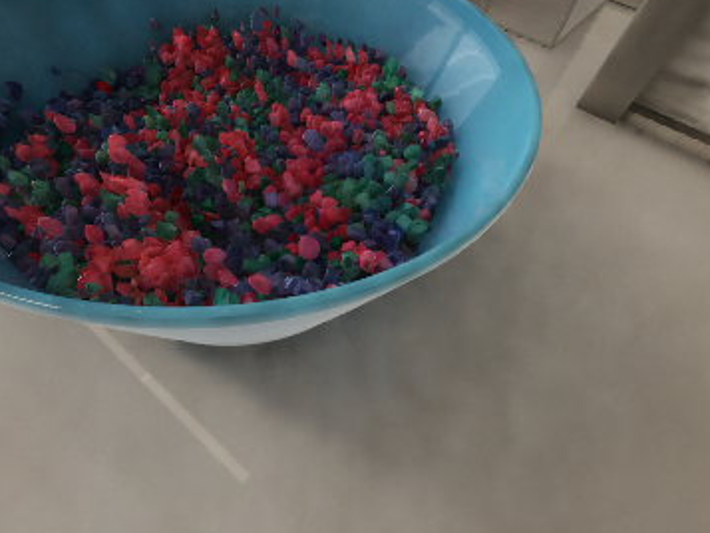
Query: Which is further into the scene, the spot at (176, 402) or the spot at (691, 351)? Reply in plain English.
Result: Looks like the spot at (691, 351).
Query: Who is nearer to the camera, the blue bowl at (26, 16) or the spot at (679, 108)? Reply in plain English.
Result: The nearer one is the blue bowl at (26, 16).
Query: How far is the spot at (424, 64) from me, looking through this camera? Round it. Reply in plain English.
Result: 17cm, roughly.
Query: how far away is the blue bowl at (26, 16) from the spot at (691, 351)
Round it. Reply in plain English.
Result: About 26cm.
Query: Camera distance of the spot at (611, 420)? Round it. Reply in plain English.
Result: The depth is 14cm.
Query: How much distance separates the camera from the spot at (635, 514)? Round it. Reply in plain English.
Result: Around 12cm.
Query: how far is the spot at (679, 108) from the spot at (611, 420) in real life
Round it. Reply in plain English.
Result: It comes to 19cm.
Query: Need depth of the spot at (349, 215) from the camera. Round it. Reply in plain English.
Result: Around 13cm.
